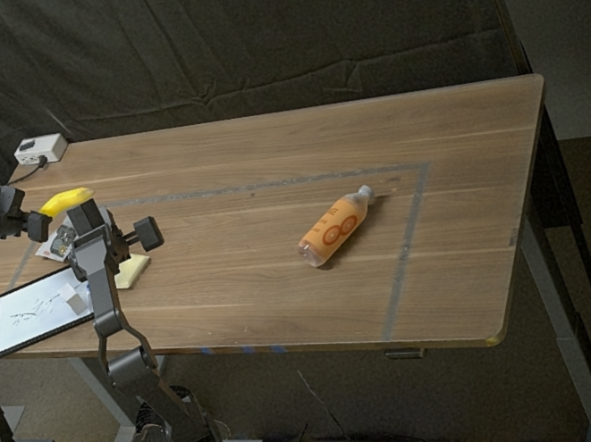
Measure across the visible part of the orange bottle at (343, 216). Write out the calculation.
Physical size ≈ 19.9 cm
Opposite edges: (304, 260), (366, 192)
Size in the image = √((366 - 304)² + (260 - 192)²) = 92 px
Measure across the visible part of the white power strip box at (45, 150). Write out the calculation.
Physical size ≈ 15.4 cm
Opposite edges: (14, 155), (67, 148)
Size in the image = √((67 - 14)² + (155 - 148)²) = 53 px
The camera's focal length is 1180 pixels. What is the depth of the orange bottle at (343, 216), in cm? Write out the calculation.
Depth = focal length × physical size / size in the image = 1180 × 19.9 / 92 = 255.2 cm
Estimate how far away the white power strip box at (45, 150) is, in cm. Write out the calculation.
Depth = focal length × physical size / size in the image = 1180 × 15.4 / 53 = 342.9 cm
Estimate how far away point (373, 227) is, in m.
2.522
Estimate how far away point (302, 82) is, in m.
2.903
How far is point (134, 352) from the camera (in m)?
1.961
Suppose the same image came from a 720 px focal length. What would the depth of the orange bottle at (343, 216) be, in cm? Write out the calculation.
Depth = focal length × physical size / size in the image = 720 × 19.9 / 92 = 155.7 cm
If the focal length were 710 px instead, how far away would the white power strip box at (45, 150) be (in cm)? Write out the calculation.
Depth = focal length × physical size / size in the image = 710 × 15.4 / 53 = 206.3 cm
